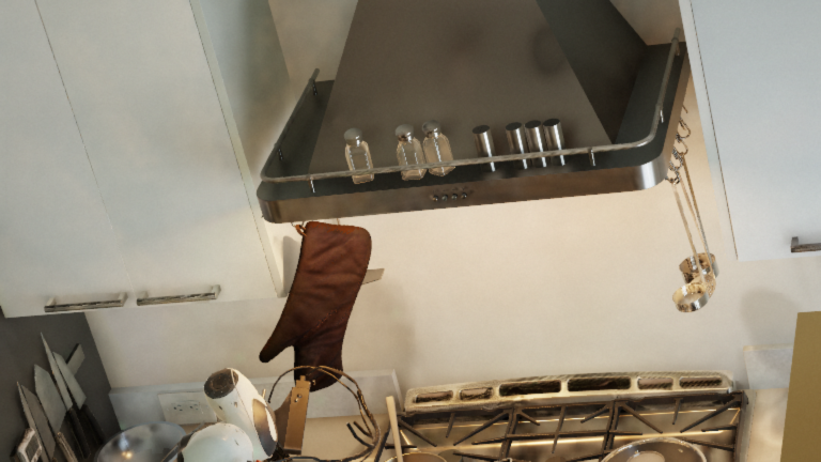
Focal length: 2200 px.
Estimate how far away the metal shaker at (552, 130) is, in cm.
385.0
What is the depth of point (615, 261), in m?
4.510
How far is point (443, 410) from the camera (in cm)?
469.6
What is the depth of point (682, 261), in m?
4.291
